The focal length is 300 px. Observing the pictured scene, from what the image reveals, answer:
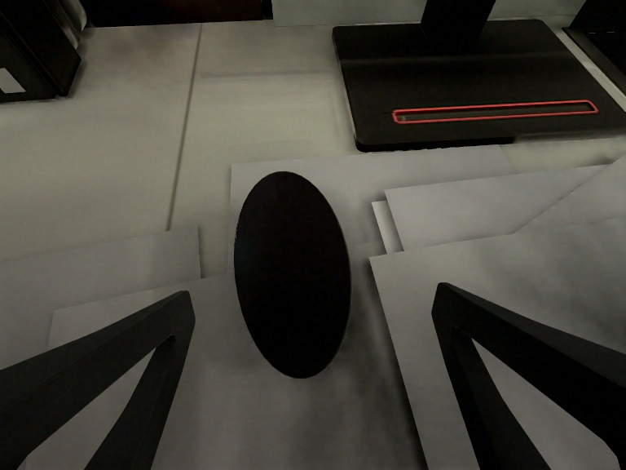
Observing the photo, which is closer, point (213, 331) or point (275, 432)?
point (275, 432)

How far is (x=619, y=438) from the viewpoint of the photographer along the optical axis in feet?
0.141

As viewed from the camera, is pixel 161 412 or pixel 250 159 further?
pixel 250 159

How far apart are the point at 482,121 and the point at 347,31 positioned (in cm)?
17.0

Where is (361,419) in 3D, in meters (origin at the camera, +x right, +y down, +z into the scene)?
(0.023, 0.089, 0.145)

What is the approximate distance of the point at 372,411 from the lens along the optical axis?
0.147 meters

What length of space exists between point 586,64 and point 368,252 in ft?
1.055

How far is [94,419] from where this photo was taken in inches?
5.67

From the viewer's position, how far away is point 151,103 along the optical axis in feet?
0.871

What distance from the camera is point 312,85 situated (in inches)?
11.03

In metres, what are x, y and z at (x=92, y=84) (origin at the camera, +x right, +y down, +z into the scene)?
(-0.204, -0.139, 0.278)

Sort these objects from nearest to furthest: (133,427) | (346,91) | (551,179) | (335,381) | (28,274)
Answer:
(133,427) → (335,381) → (28,274) → (551,179) → (346,91)

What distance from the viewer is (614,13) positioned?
31.7cm

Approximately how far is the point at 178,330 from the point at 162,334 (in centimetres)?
1.0

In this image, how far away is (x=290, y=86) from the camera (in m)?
0.279

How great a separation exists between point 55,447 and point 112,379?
0.125 metres

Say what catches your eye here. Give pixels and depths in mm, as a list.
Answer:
- black mouse [297,227]: 157 mm
- white paper [468,217]: 191 mm

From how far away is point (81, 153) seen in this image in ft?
0.770
